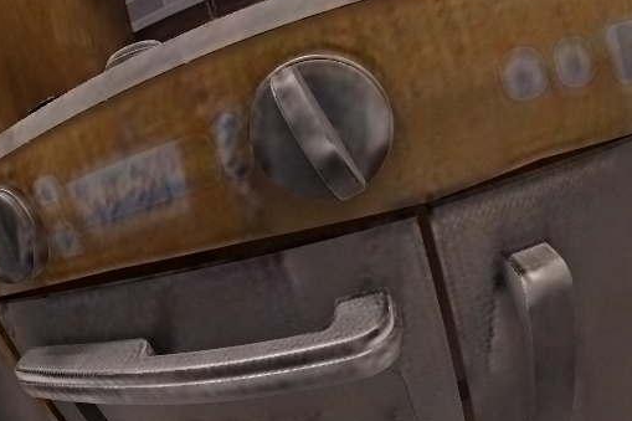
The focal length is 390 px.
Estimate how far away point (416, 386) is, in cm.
17.8
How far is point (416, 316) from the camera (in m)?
0.168
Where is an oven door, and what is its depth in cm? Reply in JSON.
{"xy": [348, 407], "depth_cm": 20.4}
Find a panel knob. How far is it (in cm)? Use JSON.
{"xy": [324, 138], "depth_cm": 11.9}
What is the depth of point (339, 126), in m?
0.140
